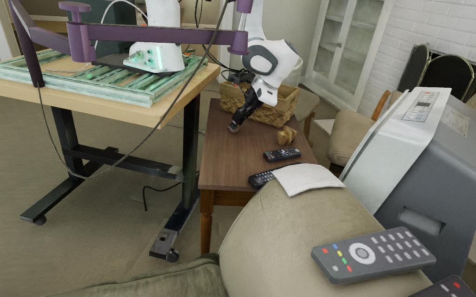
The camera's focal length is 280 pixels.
The width of the remote control located at (402, 248) is 0.07 m.
A string stretched from the small black remote control located at (276, 153) to the paper napkin located at (305, 177) would measure 0.30 m.
Of the small black remote control located at (276, 153) and the remote control located at (402, 248), nearest the camera position is the remote control.
